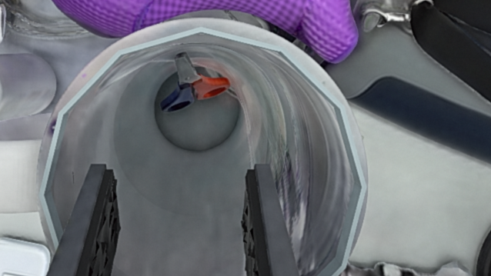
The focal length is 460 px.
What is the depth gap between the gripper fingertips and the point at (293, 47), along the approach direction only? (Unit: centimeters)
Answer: ~3.1 cm
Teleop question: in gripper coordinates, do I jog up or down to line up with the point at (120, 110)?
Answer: down
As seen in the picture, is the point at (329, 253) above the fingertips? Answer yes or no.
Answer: no
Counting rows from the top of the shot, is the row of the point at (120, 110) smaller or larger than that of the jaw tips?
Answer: smaller
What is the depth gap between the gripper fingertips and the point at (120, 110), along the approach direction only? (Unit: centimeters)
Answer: ~12.2 cm
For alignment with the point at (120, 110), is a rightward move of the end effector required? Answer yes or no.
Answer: no
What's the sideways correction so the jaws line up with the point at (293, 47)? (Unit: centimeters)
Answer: 3.3 cm to the right
